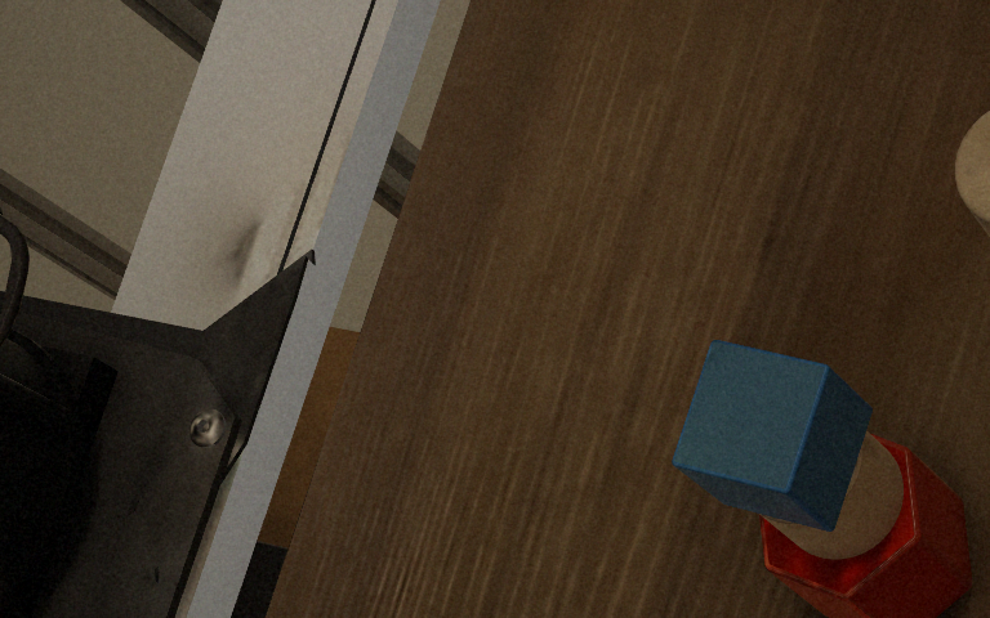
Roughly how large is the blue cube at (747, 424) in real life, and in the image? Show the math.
Actual span: about 3.9 cm
Edge pixels: (689, 406), (856, 460)
Apparent span = sqrt((856 - 689)^2 + (460 - 406)^2) = 176 px
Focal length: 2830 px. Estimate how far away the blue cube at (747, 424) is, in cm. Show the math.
Distance from the camera = focal length * actual span / apparent span = 2830 * 3.9 / 176 = 62.7 cm
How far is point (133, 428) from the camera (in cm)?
78.9
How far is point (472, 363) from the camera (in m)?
0.739
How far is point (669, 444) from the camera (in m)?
0.705
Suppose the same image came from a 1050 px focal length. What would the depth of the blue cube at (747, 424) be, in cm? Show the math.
Distance from the camera = focal length * actual span / apparent span = 1050 * 3.9 / 176 = 23.3 cm
